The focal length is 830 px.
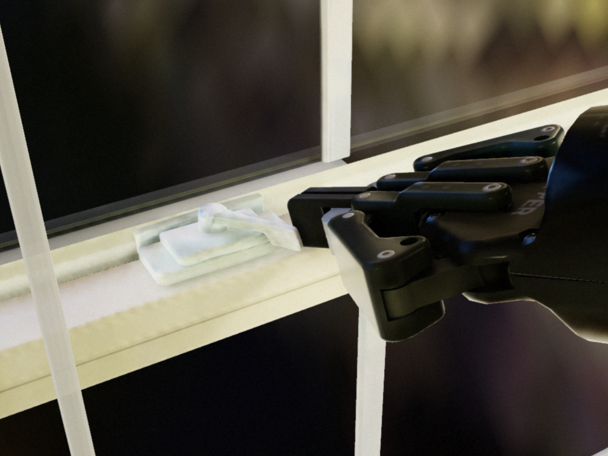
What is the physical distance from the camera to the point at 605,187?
0.23 m

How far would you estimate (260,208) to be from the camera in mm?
384

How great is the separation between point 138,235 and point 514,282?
170 millimetres

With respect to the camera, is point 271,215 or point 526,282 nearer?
point 526,282

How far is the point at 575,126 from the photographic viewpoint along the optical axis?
0.25 m

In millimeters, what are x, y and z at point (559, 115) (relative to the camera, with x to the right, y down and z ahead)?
(139, -61, 461)

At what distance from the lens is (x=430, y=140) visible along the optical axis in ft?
1.40

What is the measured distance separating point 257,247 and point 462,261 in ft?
0.39

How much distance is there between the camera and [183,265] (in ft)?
1.12

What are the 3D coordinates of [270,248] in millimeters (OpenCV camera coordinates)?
(-15, 9, 359)

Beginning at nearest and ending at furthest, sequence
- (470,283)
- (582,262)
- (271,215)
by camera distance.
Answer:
(582,262) < (470,283) < (271,215)

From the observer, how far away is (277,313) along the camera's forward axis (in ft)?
1.22

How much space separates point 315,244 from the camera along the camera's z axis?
0.35 m

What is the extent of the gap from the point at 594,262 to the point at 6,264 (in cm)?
22.7

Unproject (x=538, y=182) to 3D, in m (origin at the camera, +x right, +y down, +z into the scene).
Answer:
(0.080, -0.016, 0.288)

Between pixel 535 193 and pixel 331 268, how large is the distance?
0.12 metres

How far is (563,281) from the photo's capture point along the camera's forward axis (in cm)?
24.1

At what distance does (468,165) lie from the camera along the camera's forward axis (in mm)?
304

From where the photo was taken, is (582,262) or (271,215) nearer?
(582,262)

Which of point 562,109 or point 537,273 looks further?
point 562,109

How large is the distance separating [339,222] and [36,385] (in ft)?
0.45

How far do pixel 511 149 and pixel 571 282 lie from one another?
99 millimetres

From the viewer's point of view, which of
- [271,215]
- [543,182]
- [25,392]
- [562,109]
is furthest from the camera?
[562,109]
